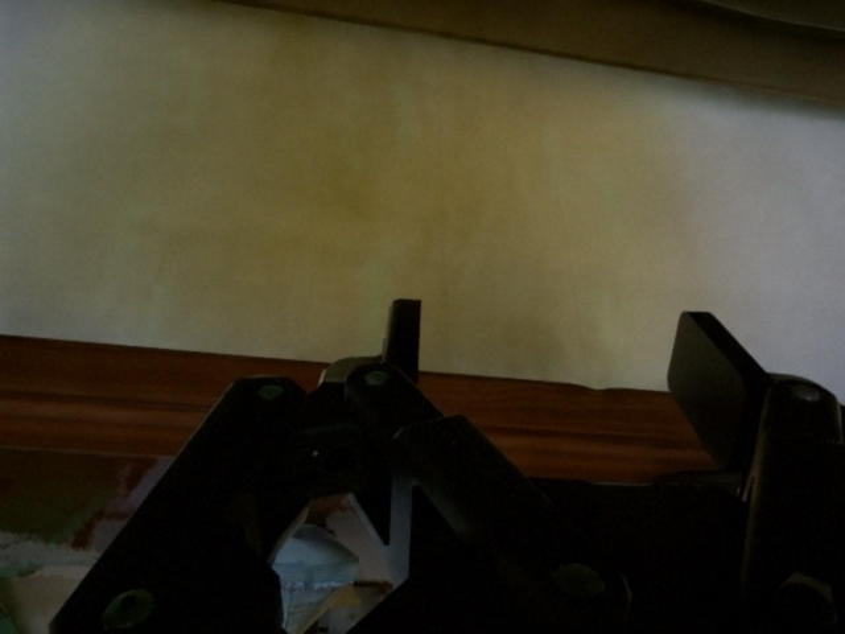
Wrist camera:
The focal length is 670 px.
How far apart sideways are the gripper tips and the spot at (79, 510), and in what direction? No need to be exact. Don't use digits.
nineteen centimetres left
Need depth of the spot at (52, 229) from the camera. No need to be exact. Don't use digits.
thirty-seven centimetres
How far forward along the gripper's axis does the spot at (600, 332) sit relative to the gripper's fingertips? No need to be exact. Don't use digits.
twenty-one centimetres
